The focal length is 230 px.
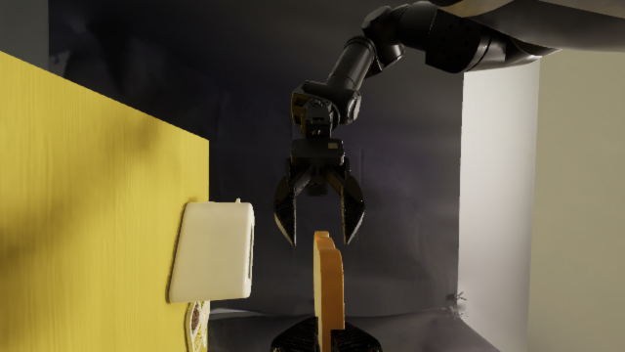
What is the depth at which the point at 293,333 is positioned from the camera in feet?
0.476

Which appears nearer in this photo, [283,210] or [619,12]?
[619,12]

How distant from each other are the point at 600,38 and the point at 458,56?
0.545ft

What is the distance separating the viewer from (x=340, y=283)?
0.151 metres

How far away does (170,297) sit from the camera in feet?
1.552

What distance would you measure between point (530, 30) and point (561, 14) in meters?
0.032

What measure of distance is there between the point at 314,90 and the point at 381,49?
24.2 cm

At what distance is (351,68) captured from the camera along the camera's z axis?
0.503 m

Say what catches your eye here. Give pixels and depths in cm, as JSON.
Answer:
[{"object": "white divided dish", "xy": [198, 320], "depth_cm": 64.1}, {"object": "bread slice", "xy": [325, 265], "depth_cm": 15.5}, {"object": "cream toaster", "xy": [202, 268], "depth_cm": 50.0}]

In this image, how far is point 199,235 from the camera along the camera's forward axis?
0.529 m

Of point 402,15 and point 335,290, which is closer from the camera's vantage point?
point 335,290

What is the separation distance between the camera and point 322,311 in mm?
152

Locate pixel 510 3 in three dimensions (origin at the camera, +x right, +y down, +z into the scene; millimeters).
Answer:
(136, -118, 157)

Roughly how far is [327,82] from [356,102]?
8.1cm

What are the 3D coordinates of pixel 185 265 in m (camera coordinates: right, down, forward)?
(-0.277, 0.194, 0.496)

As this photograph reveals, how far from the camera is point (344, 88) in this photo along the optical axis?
0.472 metres

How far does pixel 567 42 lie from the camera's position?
0.647 ft

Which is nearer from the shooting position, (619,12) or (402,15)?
(619,12)
